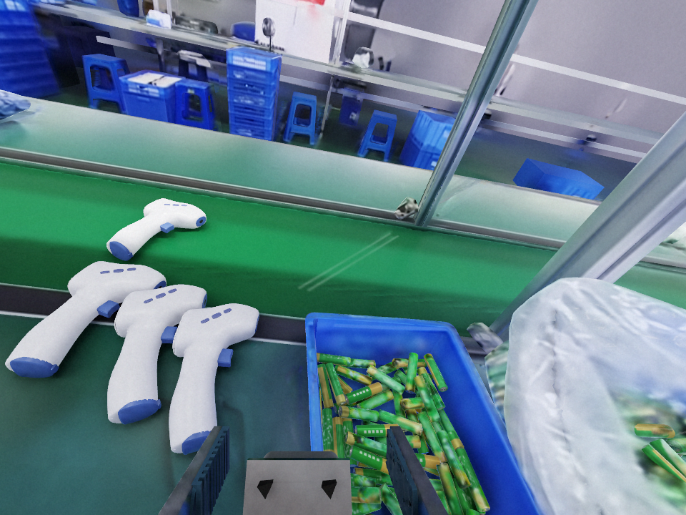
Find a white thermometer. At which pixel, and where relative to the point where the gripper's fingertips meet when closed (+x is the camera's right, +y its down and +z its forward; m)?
[95,288], offset (-0.269, -0.071, 0.136)

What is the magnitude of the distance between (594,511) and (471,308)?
1.131 ft

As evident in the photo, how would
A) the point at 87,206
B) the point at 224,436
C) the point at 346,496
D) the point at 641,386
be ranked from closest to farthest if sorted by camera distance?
the point at 346,496
the point at 224,436
the point at 641,386
the point at 87,206

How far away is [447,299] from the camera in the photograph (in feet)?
1.684

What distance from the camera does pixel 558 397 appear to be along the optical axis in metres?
0.223

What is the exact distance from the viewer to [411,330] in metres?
0.323

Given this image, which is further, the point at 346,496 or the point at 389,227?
the point at 389,227

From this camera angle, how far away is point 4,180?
1.480 ft

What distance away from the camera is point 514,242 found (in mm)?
749

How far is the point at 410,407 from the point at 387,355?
0.063 metres

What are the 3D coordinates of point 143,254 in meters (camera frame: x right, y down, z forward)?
(-0.320, -0.004, 0.407)

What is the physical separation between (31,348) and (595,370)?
48.0 centimetres

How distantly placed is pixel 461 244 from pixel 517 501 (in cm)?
51.9

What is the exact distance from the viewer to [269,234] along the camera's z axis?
526mm

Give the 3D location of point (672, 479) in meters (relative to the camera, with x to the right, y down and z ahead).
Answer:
(0.241, 0.166, 0.235)

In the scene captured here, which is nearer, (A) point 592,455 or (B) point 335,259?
(A) point 592,455

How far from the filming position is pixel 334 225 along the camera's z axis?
60.8 cm

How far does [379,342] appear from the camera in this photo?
0.329m

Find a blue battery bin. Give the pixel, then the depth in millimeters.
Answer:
(323, 332), 305 millimeters
